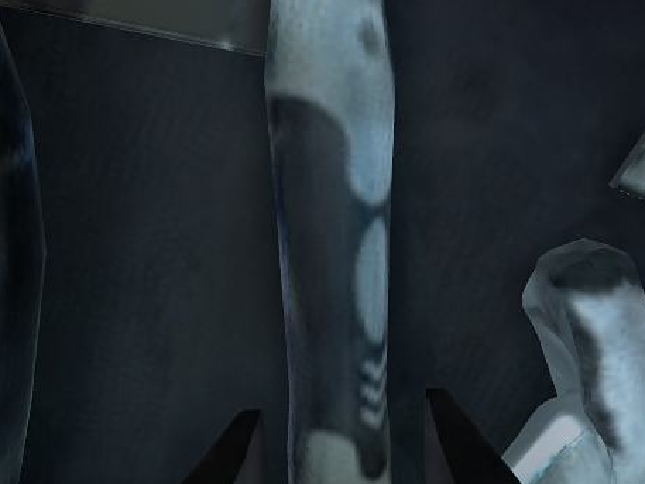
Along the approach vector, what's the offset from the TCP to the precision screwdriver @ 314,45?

0.9 centimeters

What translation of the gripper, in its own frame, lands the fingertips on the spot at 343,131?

0.1 centimeters right, 4.6 centimeters up, 0.6 centimeters forward

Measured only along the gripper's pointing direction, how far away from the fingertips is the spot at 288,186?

0.6 centimeters

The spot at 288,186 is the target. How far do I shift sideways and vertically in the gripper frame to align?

0.6 centimeters left, 3.8 centimeters up

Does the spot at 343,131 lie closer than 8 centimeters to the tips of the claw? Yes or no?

yes

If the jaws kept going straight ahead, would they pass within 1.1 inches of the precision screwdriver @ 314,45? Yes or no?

no

